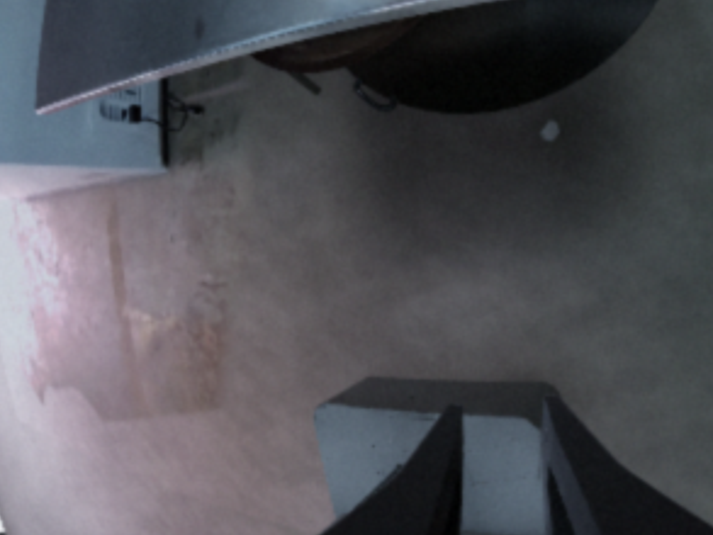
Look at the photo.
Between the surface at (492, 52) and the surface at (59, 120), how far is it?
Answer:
approx. 114.7cm
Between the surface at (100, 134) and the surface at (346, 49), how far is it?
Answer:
approx. 88.9cm
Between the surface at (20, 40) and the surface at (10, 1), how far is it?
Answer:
approx. 10.6cm
